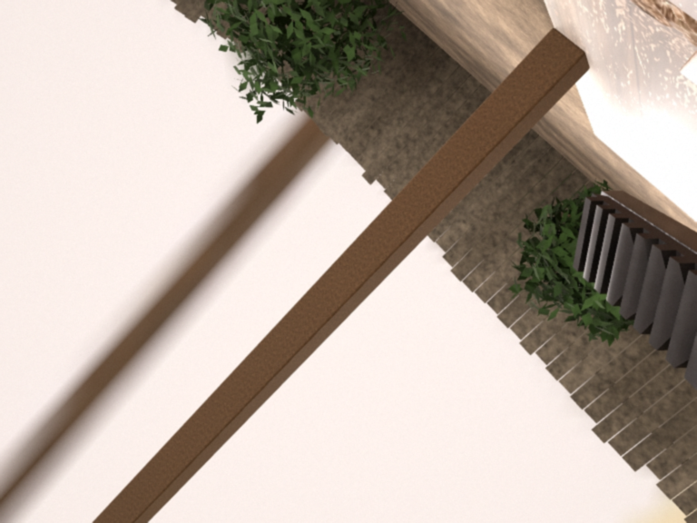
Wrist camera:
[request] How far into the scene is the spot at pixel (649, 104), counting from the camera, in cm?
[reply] 91.3 cm.
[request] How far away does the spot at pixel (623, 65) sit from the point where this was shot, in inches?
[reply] 33.4 in.
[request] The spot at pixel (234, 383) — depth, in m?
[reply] 1.192 m.
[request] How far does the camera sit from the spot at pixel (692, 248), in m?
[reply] 0.077 m.
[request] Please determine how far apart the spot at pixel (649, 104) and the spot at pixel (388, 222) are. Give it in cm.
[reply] 43.8 cm.
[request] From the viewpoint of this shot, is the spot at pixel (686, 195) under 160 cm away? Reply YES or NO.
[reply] YES.
